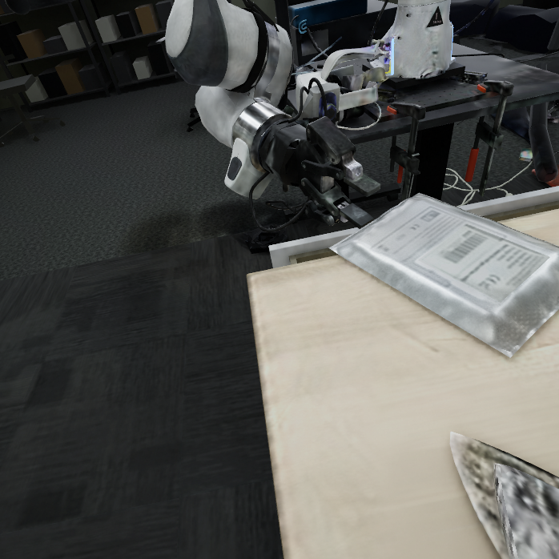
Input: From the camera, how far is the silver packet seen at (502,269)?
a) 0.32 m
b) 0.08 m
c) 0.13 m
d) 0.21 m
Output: a
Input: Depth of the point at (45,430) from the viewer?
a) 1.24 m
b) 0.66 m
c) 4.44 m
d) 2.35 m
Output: a
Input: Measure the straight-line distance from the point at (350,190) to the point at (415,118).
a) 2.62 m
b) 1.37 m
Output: b
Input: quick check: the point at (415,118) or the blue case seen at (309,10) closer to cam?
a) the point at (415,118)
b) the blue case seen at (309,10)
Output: a
